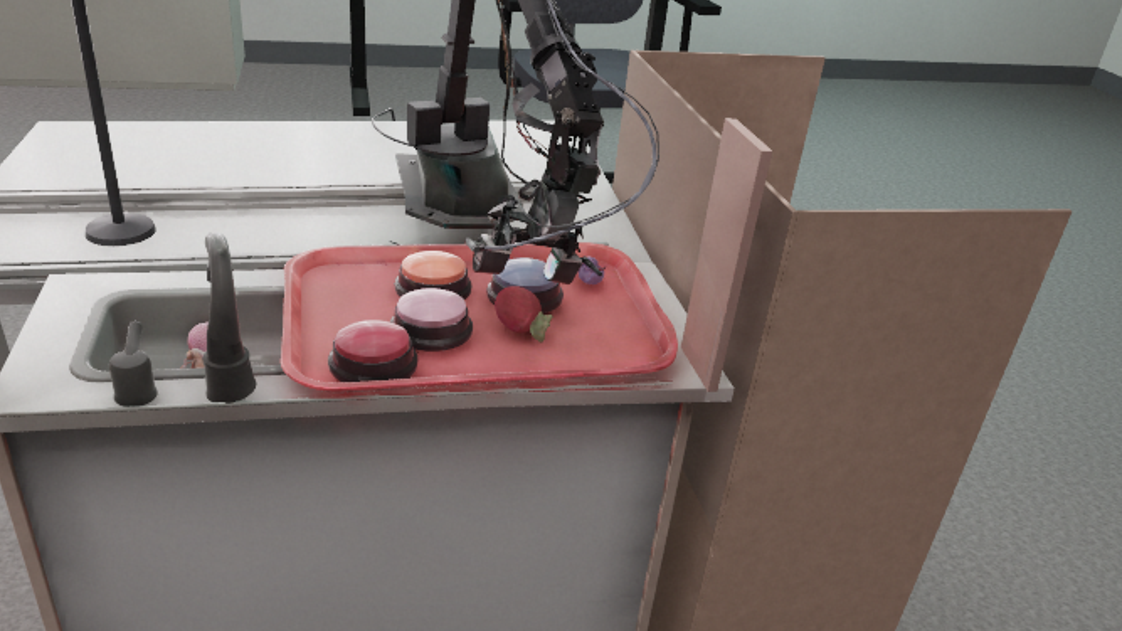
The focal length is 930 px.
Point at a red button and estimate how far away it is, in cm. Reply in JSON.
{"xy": [354, 349], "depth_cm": 89.4}
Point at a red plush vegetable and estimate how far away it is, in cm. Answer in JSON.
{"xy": [515, 317], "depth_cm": 98.7}
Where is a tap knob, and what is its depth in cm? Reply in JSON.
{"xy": [128, 362], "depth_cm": 84.5}
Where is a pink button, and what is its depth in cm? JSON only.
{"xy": [443, 313], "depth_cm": 96.2}
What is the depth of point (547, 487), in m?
1.02
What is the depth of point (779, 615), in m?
1.18
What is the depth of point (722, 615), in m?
1.16
